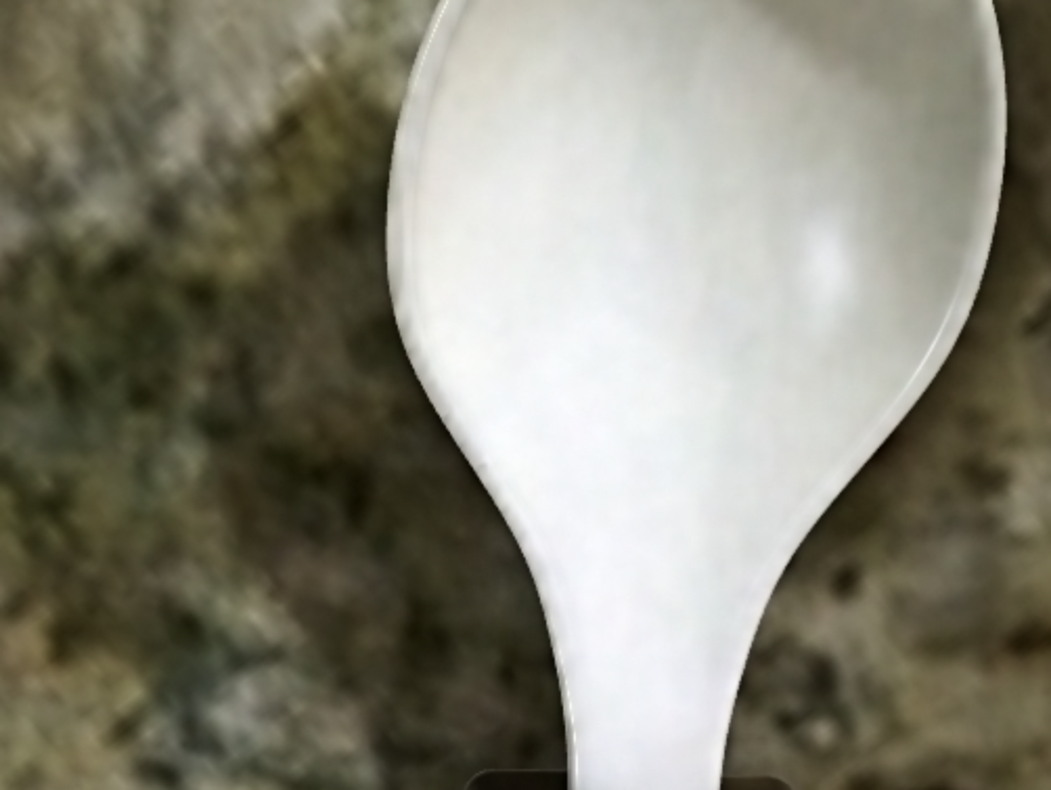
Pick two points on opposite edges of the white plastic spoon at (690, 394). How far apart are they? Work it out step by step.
Real size ≈ 3.2 cm
Edges: (389, 289), (870, 458)
Size in pixels = sqrt((870 - 389)^2 + (458 - 289)^2) = 510 px
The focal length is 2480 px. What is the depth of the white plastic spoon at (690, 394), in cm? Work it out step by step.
Depth = focal length * real size / size in pixels = 2480 * 3.2 / 510 = 15.6 cm
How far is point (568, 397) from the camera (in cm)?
15.9
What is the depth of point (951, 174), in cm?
14.9
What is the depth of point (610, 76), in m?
0.15
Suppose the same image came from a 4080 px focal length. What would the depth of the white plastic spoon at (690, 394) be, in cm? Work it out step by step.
Depth = focal length * real size / size in pixels = 4080 * 3.2 / 510 = 25.6 cm
